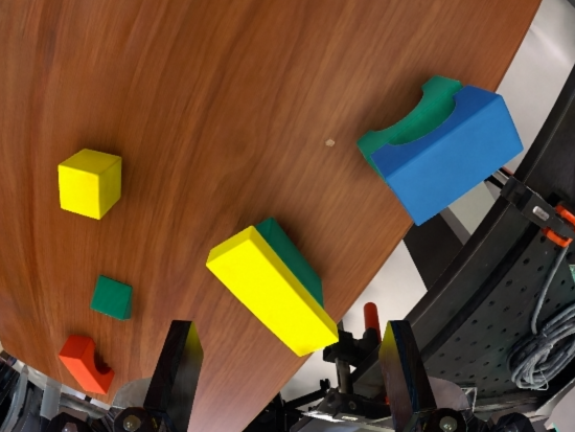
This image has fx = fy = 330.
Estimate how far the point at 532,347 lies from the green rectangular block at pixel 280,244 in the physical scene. around 12.4 in
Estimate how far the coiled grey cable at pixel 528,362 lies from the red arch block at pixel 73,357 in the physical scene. around 17.9 in
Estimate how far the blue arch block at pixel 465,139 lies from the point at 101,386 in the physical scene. around 14.1 in
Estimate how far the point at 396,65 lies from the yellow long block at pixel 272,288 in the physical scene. around 5.3 in
